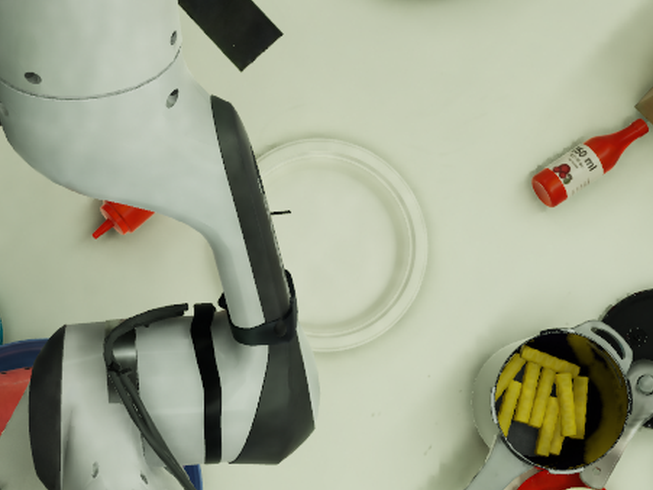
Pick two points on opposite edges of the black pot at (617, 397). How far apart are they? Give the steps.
Real size ~ 11.4 cm
Opposite edges: (499, 350), (561, 473)
Size in pixels = sqrt((561 - 499)**2 + (473 - 350)**2) = 138 px
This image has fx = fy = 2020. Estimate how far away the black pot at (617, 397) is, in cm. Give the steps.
Depth = focal length * real size / size in pixels = 2020 * 11.4 / 138 = 166.9 cm
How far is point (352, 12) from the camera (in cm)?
172.8
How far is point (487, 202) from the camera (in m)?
1.72
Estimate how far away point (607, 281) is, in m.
1.73
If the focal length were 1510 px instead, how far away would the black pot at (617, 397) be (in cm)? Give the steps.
Depth = focal length * real size / size in pixels = 1510 * 11.4 / 138 = 124.7 cm
